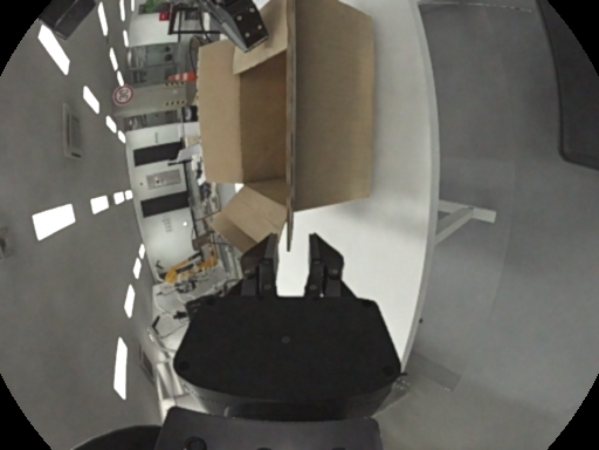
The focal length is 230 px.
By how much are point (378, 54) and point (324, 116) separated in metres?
0.10

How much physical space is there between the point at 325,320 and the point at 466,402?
5.273ft

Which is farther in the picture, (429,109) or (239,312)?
(429,109)

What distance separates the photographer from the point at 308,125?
0.18 metres

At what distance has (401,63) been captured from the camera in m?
0.17

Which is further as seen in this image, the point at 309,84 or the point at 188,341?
the point at 309,84

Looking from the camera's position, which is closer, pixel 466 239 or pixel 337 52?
pixel 337 52

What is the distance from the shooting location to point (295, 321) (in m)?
0.08

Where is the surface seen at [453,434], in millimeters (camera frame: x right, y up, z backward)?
(1085, -1473, -871)

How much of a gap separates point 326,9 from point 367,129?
132 millimetres

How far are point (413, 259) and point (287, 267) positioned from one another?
315 mm

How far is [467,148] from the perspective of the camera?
0.73 m

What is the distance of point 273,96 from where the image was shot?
288mm

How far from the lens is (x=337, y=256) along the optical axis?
0.15m

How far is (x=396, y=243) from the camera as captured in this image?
23.9 centimetres

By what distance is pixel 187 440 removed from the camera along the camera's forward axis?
25 millimetres

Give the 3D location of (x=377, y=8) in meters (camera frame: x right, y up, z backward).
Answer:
(0.085, 0.235, -0.162)

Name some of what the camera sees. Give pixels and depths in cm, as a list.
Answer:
- brown cardboard box (318,104): 18.0 cm
